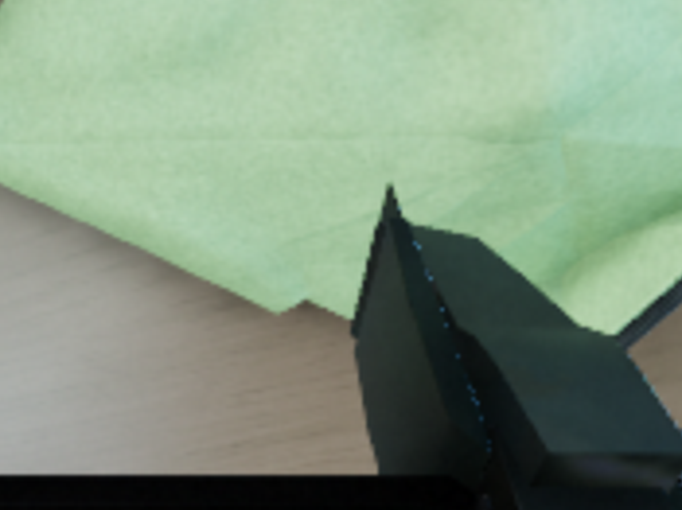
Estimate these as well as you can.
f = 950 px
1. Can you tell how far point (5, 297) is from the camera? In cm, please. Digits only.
27.7
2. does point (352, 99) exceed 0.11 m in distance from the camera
Yes.
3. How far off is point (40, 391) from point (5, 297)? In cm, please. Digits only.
3.3
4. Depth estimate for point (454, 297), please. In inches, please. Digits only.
4.2
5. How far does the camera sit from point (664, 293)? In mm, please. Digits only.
267
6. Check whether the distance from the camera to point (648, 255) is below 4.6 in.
No.
